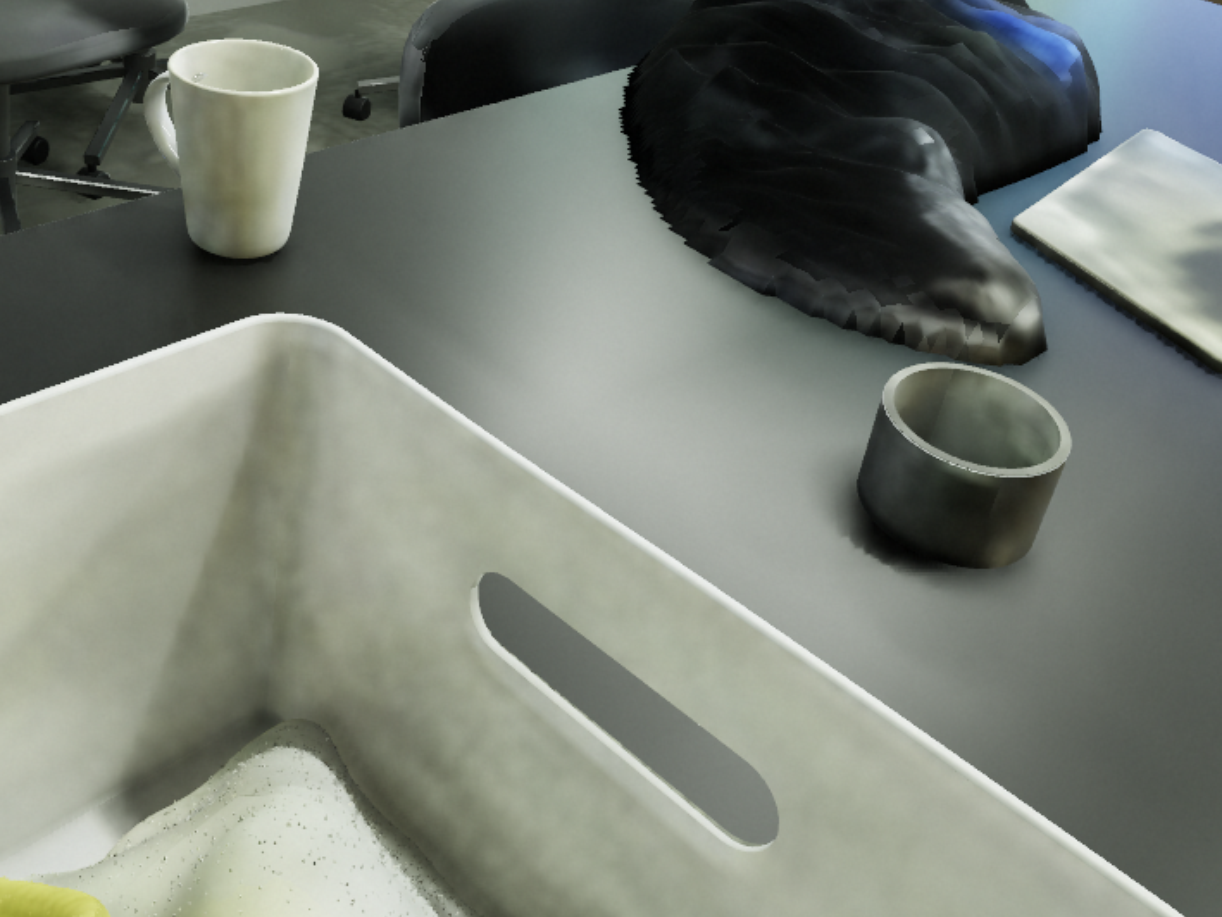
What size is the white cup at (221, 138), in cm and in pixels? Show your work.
Real span ≈ 12.3 cm
Edges: (203, 248), (239, 39)
Apparent span = sqrt((239 - 203)^2 + (248 - 39)^2) = 212 px
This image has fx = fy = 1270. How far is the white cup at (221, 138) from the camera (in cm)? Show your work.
Distance from the camera = focal length * real span / apparent span = 1270 * 12.3 / 212 = 73.7 cm
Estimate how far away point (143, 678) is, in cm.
40.7
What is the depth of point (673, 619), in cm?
30.8
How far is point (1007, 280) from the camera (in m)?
0.730
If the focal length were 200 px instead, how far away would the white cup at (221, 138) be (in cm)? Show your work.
Distance from the camera = focal length * real span / apparent span = 200 * 12.3 / 212 = 11.6 cm
